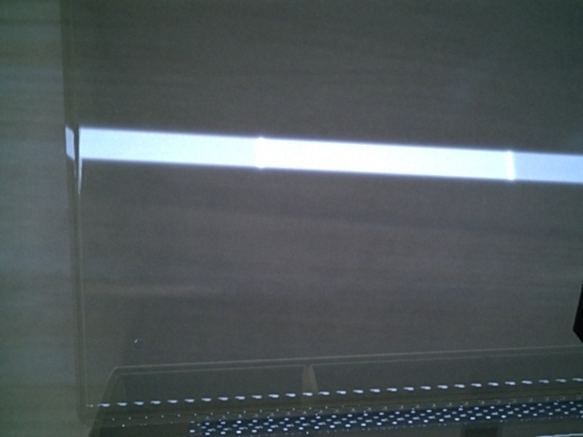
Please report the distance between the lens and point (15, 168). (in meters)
0.164 m

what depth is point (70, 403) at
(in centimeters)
19.5 cm

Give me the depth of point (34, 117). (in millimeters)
159 mm

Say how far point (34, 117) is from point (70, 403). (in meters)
0.095 m

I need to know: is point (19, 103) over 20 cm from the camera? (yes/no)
No

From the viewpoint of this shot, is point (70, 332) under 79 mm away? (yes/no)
No

